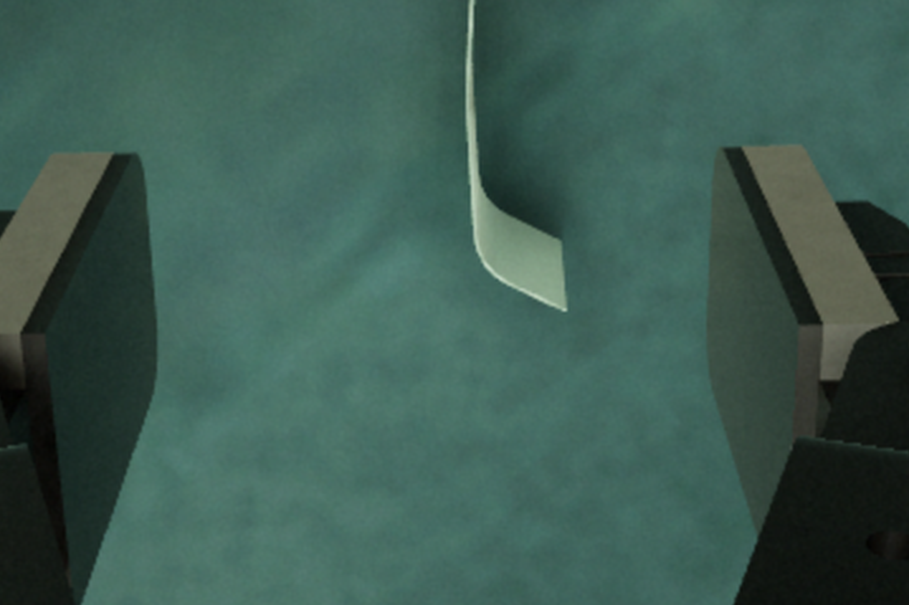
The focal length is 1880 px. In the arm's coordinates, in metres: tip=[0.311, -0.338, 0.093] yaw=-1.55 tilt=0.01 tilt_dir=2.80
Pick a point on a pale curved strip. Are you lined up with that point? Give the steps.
Pale curved strip: at (525, 269)
Where the gripper would land: (438, 46)
Error right in the picture: about 0.009 m
Error up in the picture: about -0.022 m
Picture right, in the arm's axes = (cos(yaw), sin(yaw)) = (cos(-1.55), sin(-1.55)) = (0.021, -1.000)
Picture up, in the arm's axes = (-sin(yaw), cos(yaw)) = (1.000, 0.021)
Move = error right * picture right + error up * picture up = 0.009 * (0.021, -1.000) + (-0.022) * (1.000, 0.021) = (-0.022, -0.009) m
Target = tip + move = (0.311, -0.338) + (-0.022, -0.009) = (0.289, -0.347) m
Distance to move = sqrt((-0.022)^2 + (-0.009)^2) = 0.024 m
Lined up (within 0.02 m)? 0.024 >= 0.02, so no
